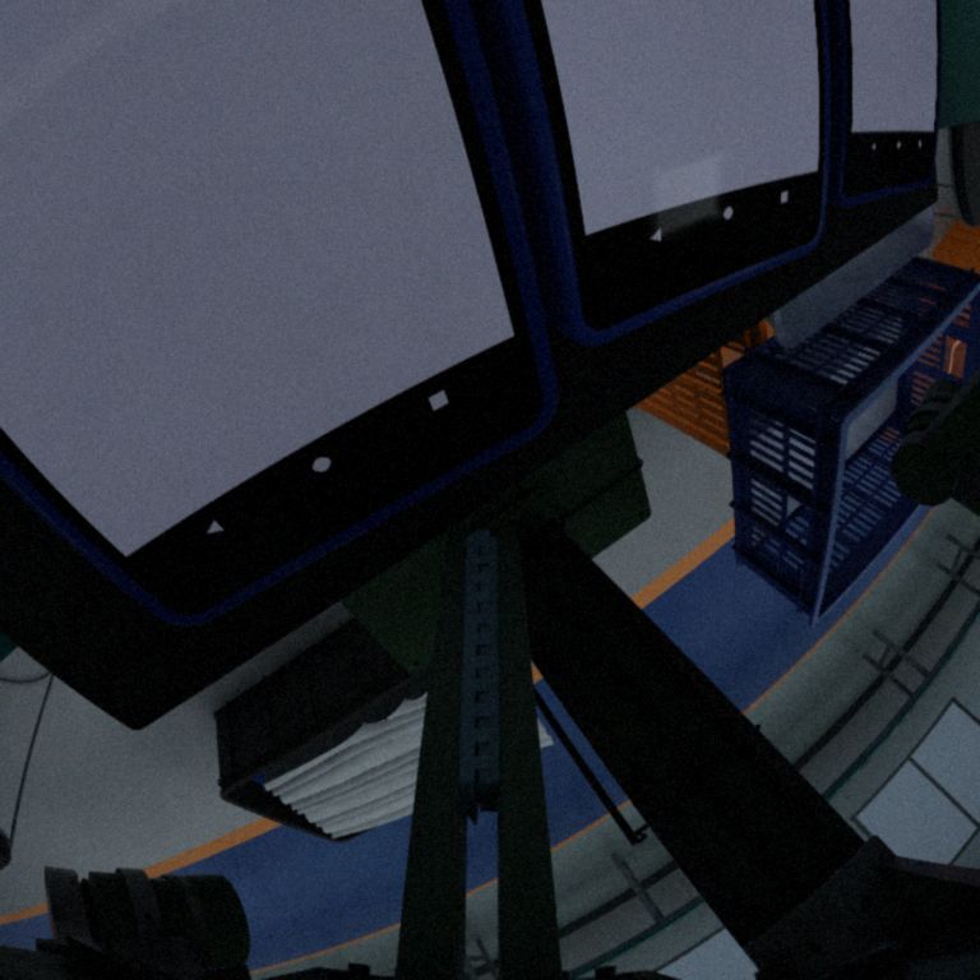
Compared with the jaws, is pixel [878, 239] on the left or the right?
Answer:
Right.
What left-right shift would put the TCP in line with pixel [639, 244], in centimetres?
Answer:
2.6 cm right.
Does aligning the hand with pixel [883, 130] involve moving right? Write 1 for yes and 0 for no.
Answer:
1
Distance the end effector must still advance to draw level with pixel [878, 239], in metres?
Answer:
~0.091 m.
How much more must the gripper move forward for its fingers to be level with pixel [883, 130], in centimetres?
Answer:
~6.5 cm.
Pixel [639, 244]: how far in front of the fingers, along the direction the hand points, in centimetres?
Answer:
~2.0 cm.
